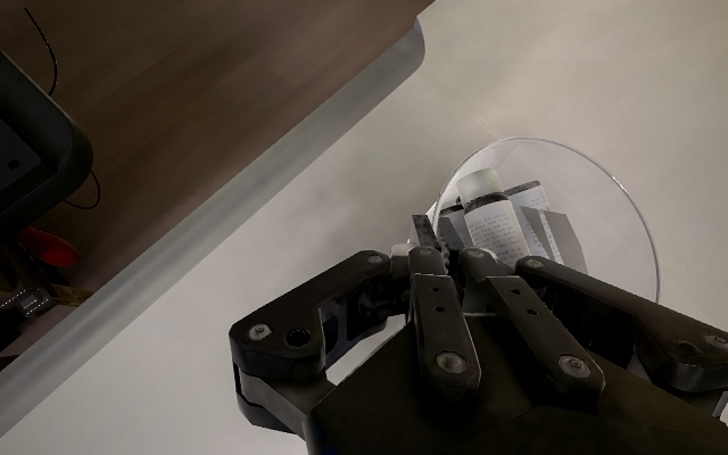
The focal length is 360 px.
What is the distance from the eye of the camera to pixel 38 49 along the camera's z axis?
1.01 m

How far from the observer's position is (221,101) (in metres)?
1.04

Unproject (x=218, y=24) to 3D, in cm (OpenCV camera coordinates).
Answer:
(-44.4, -62.2, 109.9)

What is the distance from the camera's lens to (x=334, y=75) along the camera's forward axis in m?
1.11

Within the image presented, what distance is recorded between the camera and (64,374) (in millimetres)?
210

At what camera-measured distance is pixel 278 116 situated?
3.446 ft

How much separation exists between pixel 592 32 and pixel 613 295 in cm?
32.4

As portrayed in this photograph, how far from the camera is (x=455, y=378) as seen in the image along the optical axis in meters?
0.07

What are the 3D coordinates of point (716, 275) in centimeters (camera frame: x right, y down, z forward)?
(27.5, 3.8, 28.1)

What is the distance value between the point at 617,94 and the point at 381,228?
0.799 ft

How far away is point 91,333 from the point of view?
0.22 meters

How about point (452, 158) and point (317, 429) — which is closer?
point (317, 429)

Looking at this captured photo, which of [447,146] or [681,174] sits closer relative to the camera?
[447,146]

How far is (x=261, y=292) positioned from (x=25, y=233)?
229 mm

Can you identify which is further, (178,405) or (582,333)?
(178,405)

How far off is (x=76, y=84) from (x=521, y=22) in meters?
1.18

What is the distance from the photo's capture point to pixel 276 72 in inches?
42.71
